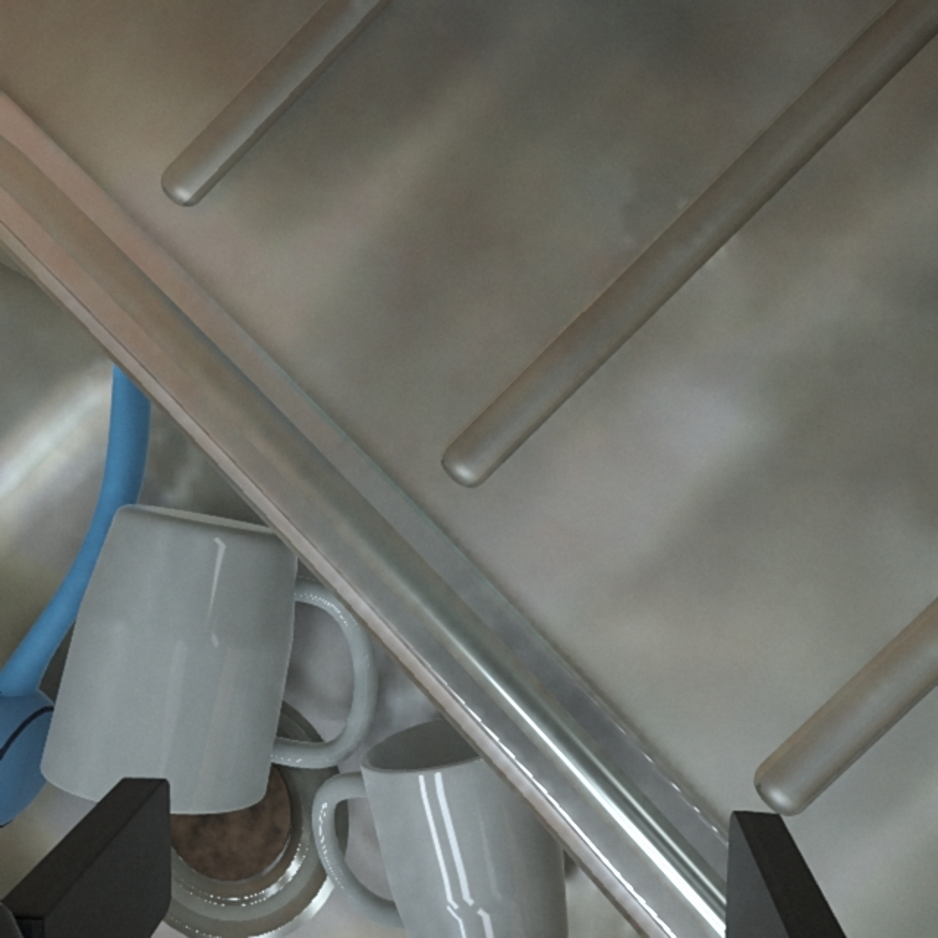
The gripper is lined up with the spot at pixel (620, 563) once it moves 1.3 in right and 1.1 in up.
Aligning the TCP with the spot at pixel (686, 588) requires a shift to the right.
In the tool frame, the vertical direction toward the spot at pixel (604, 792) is down.
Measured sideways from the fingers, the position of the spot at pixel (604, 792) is 1.1 in right.
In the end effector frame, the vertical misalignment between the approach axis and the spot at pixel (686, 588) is 0.9 in up.
